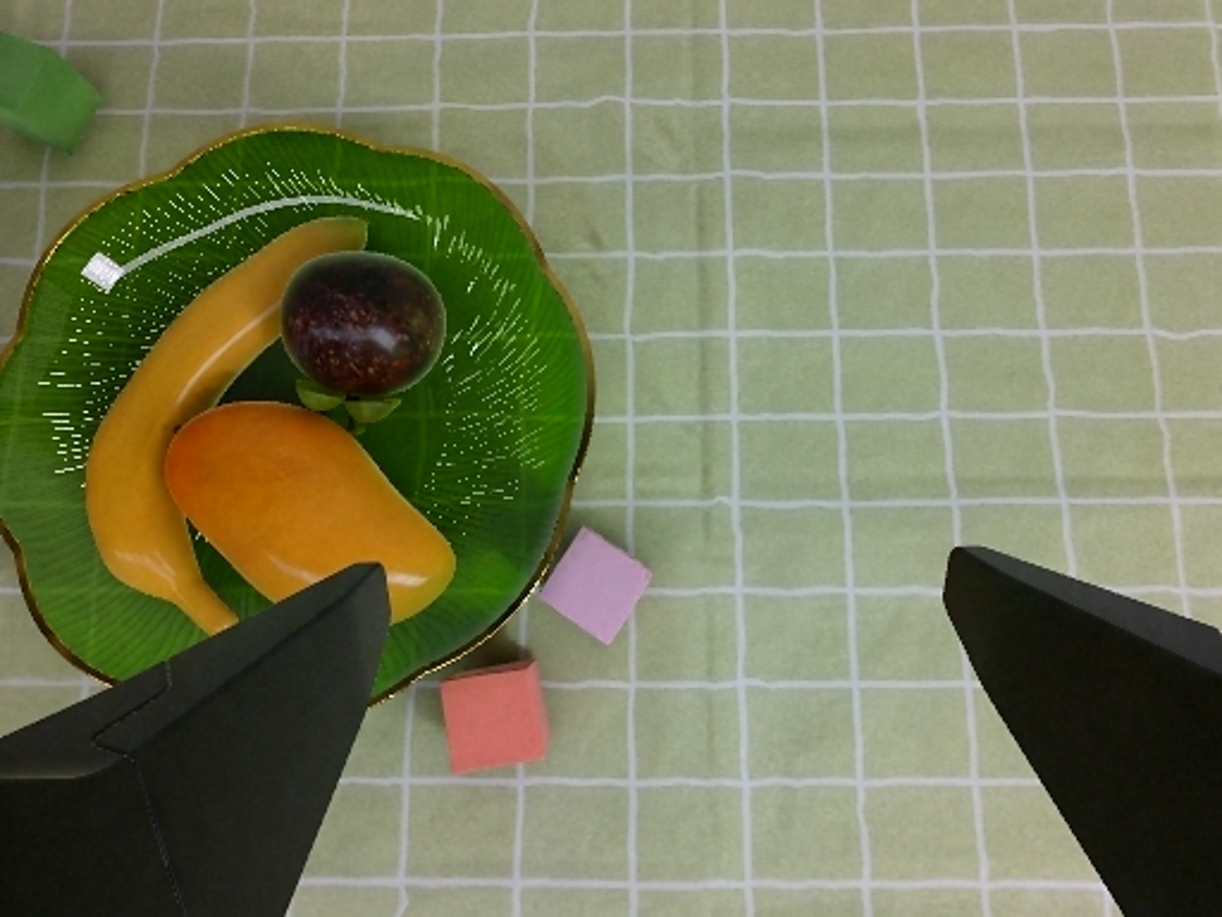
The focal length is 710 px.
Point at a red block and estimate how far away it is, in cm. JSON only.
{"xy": [473, 715], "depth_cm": 26.7}
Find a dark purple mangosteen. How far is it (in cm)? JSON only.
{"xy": [332, 333], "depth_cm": 25.9}
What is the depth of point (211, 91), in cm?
35.0
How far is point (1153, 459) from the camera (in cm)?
31.2
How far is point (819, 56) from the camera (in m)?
0.347
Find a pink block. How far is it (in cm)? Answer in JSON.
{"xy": [590, 588], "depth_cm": 27.4}
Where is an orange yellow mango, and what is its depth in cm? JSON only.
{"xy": [230, 474], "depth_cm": 25.6}
